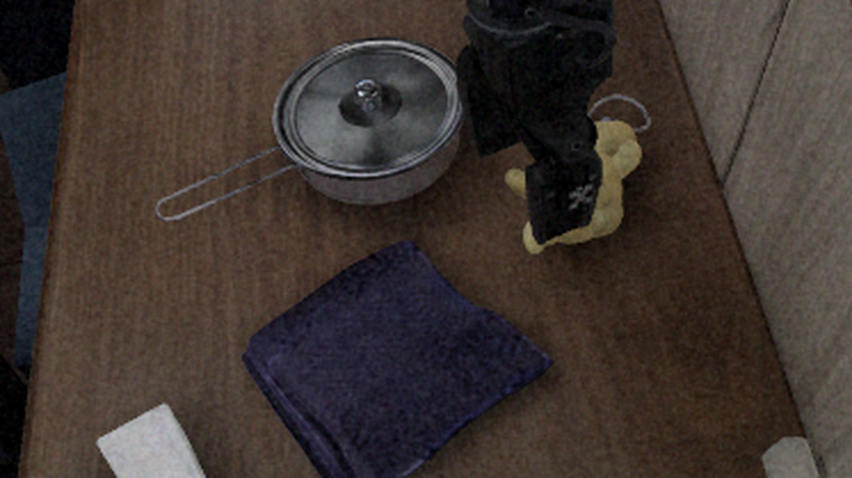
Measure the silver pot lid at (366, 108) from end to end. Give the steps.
Actual size ≈ 9.0 cm
Edges: (285, 108), (458, 108)
Apparent size = 458 − 285 = 173 px
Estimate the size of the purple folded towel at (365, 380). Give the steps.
Actual size ≈ 10.4 cm
Edges: (290, 434), (472, 304)
Apparent size = √((472 − 290)² + (434 − 304)²) = 224 px
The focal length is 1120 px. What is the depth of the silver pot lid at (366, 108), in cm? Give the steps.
Distance = focal length × actual size ÷ apparent size = 1120 × 9.0 ÷ 173 = 58.3 cm
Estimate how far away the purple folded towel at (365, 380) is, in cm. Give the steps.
Distance = focal length × actual size ÷ apparent size = 1120 × 10.4 ÷ 224 = 52.0 cm
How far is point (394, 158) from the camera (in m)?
0.55
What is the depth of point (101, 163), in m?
0.61
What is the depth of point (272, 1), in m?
0.67
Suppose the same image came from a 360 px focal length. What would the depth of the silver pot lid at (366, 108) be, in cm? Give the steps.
Distance = focal length × actual size ÷ apparent size = 360 × 9.0 ÷ 173 = 18.7 cm
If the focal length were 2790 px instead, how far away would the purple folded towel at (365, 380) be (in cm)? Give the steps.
Distance = focal length × actual size ÷ apparent size = 2790 × 10.4 ÷ 224 = 129.5 cm
